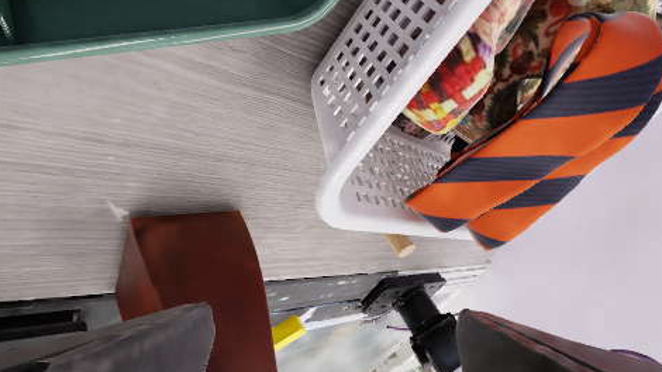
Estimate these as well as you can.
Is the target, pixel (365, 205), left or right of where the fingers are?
I'm going with right.

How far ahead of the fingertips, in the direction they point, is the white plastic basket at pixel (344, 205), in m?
0.136 meters along the approach axis.

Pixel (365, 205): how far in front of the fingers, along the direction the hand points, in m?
Around 0.152 meters forward.

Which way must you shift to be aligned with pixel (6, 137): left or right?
For pixel (6, 137), it's left.

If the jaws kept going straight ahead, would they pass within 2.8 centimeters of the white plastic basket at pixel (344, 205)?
No

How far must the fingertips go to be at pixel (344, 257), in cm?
Around 44.0 centimeters, I'd say.

